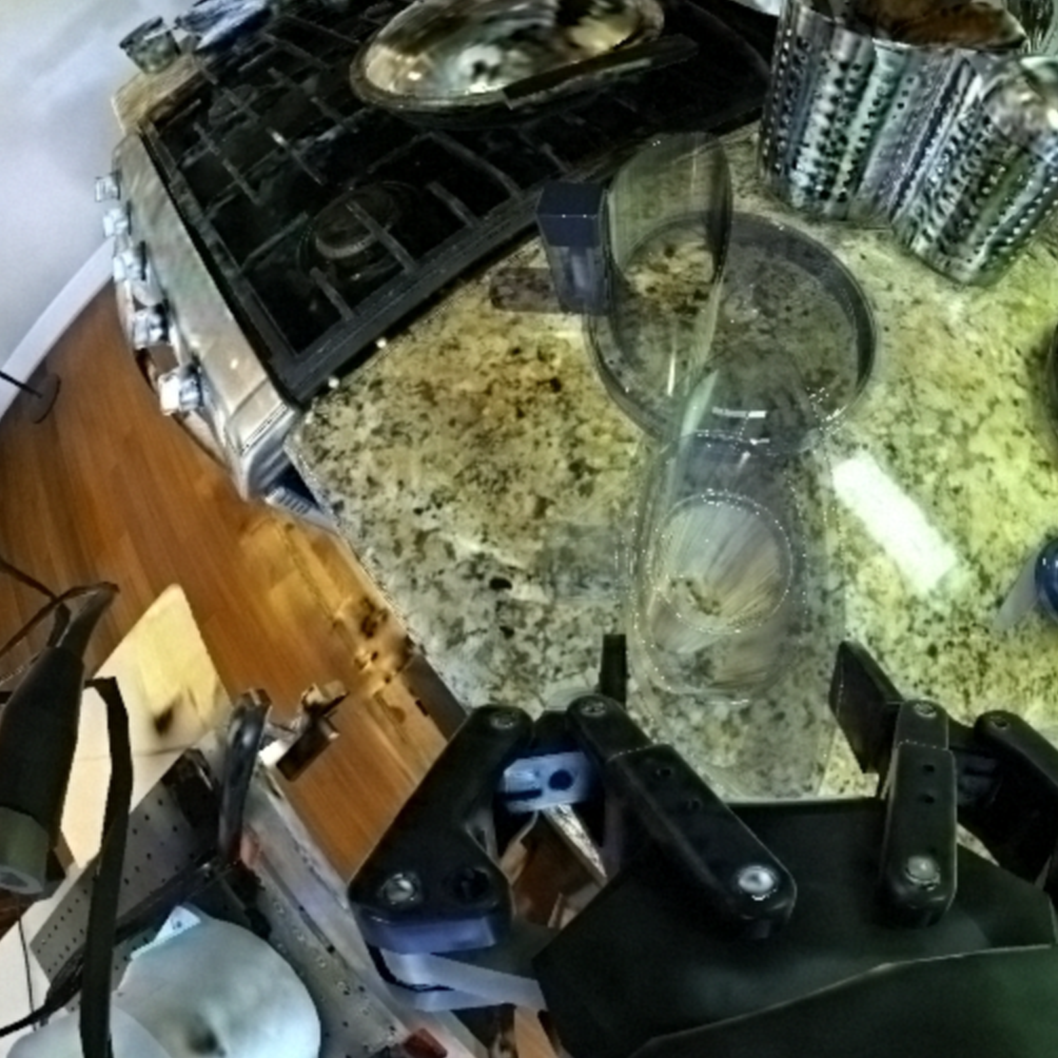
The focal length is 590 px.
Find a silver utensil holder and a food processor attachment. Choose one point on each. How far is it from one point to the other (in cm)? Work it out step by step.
Silver utensil holder: at (797, 112), depth: about 29.9 cm
Food processor attachment: at (734, 525), depth: about 18.0 cm
Gap across the image: about 32.4 cm
Depth gap = 29.9 - 18.0 = 11.9 cm
Straight-line distance = sqrt(gap across the image^2 + depth gap^2) = sqrt(32.4^2 + 11.9^2) = 34.5 cm
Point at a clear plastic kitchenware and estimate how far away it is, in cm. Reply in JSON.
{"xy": [652, 211], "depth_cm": 32.6}
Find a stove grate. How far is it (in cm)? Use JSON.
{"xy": [395, 306], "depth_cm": 37.0}
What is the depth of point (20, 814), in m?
0.033
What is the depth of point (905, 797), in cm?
8.6
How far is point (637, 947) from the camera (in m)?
0.068
